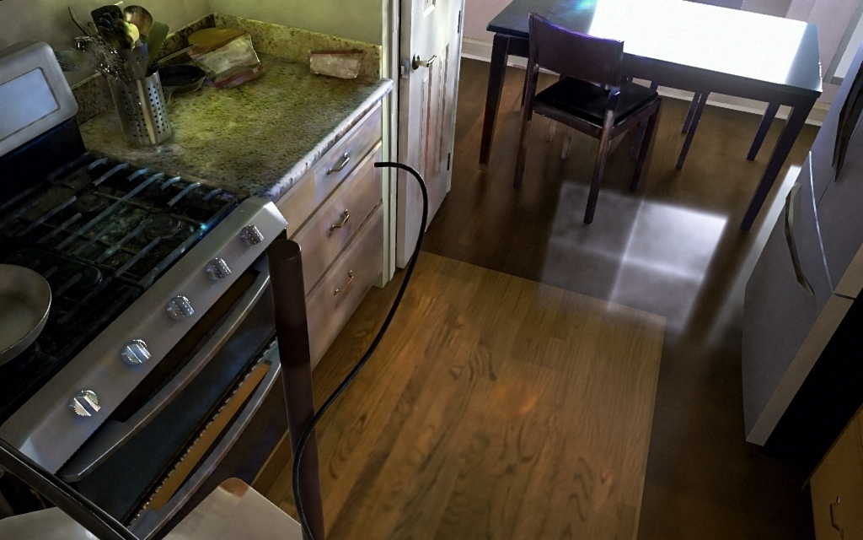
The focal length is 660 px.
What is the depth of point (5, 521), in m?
0.482
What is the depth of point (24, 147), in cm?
150.6
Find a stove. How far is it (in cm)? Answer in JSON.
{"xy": [203, 183], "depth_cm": 156.6}
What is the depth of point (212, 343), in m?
1.298
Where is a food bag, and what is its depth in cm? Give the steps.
Pixel: (242, 68)
Edge pixels: (204, 70), (256, 54)
Size in pixels = sqrt((256 - 204)^2 + (70 - 54)^2) = 54 px
Real size ≈ 17.1 cm
Depth = focal length * real size / size in pixels = 660 * 17.1 / 54 = 209.0 cm
